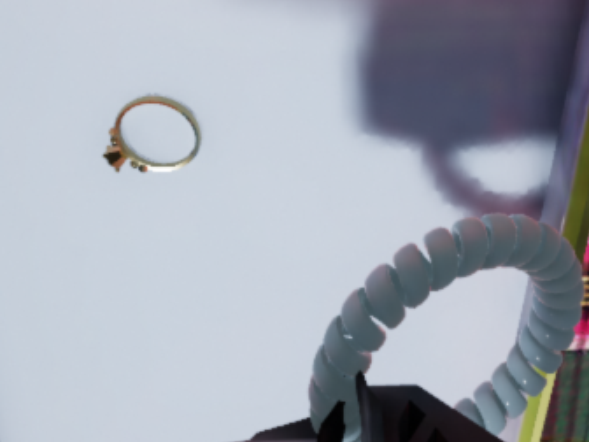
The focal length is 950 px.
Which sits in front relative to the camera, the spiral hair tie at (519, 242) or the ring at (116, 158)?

the spiral hair tie

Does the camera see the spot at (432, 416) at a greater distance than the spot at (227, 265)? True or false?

false

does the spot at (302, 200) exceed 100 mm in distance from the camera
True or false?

true

